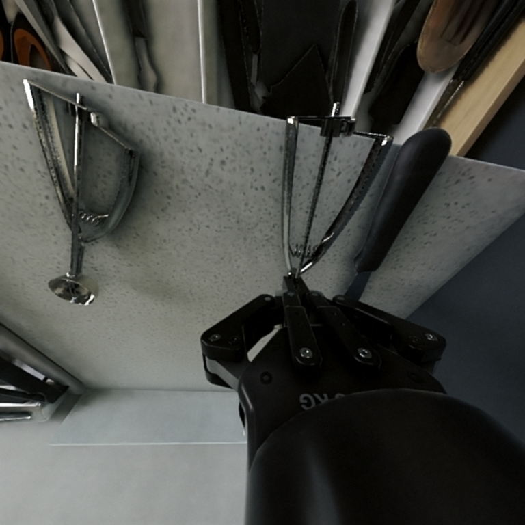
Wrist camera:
sideways move needed to align with the brown wooden spoon at 459,18?
Options: 165 millimeters left | 165 millimeters right
165 millimeters right

How far is the black spatulas at 309,17 beyond where the jaws currently end, along the gripper axis?
Options: 132 millimeters | 87 millimeters | 57 millimeters | 38 millimeters
87 millimeters

The gripper needs to line up with the black utensil at 253,41; what side-to-side move does that take?
Options: 40 millimeters left | 40 millimeters right
40 millimeters left

To get my fingers lined up with the black spatulas at 309,17, which way and how far do I move sideways?
Options: 21 millimeters right | 21 millimeters left
21 millimeters right

Would the gripper still be short of the brown wooden spoon at 459,18 after advancing 100 millimeters in the direction it points?
Options: Yes | No
No

